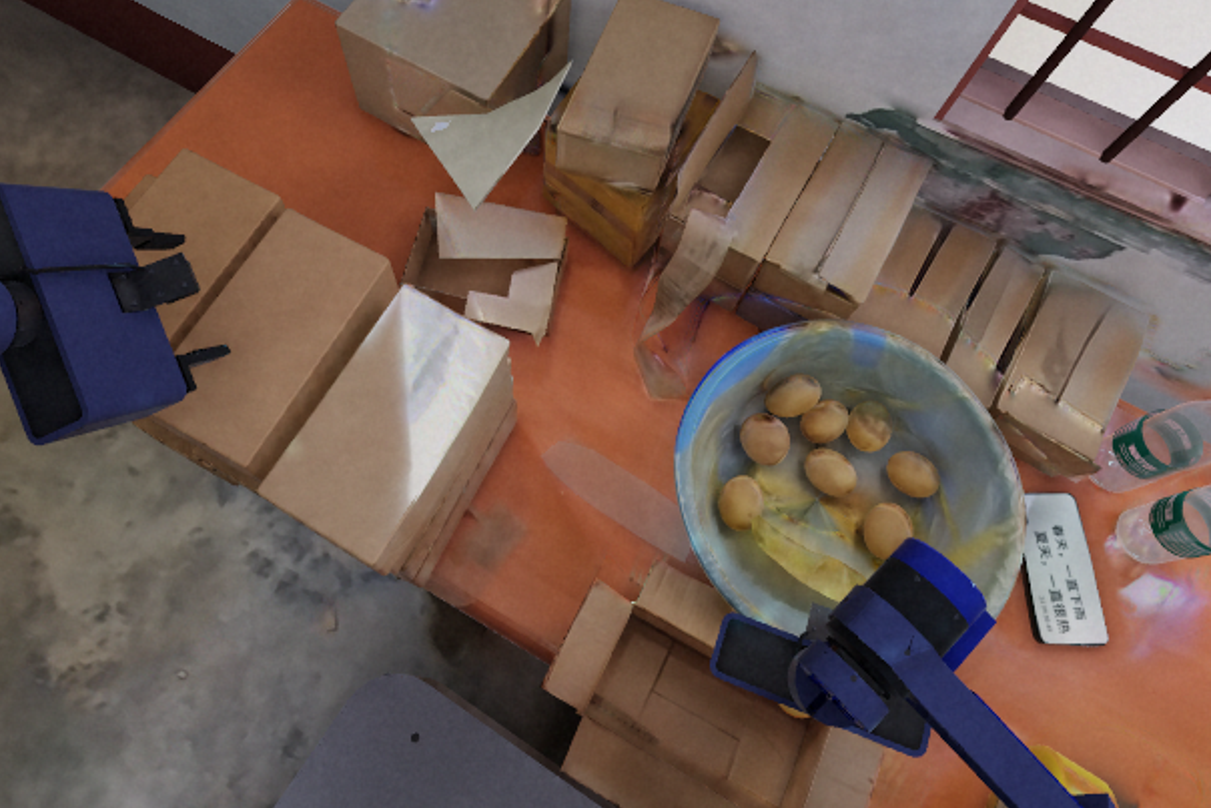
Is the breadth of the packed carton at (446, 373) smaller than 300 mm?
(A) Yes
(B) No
(A)

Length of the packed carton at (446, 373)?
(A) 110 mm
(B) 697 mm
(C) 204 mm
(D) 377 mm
(C)

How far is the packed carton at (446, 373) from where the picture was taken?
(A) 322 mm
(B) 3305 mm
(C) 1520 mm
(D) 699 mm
(D)

